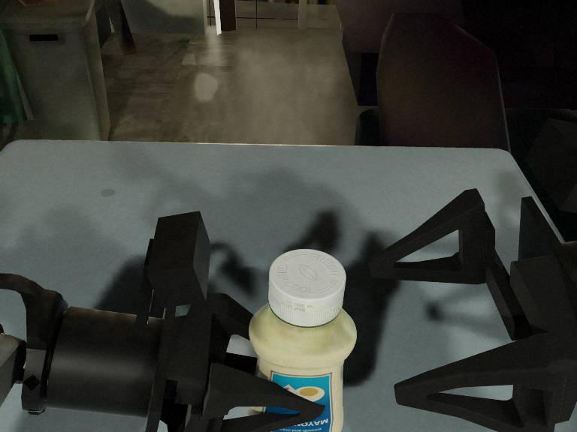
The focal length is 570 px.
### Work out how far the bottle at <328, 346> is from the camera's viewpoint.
30.8 centimeters.

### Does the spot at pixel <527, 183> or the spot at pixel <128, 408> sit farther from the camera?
The spot at pixel <527, 183>.

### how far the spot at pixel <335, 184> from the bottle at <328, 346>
51.8 centimeters.

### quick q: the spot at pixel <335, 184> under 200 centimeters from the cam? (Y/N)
Y.

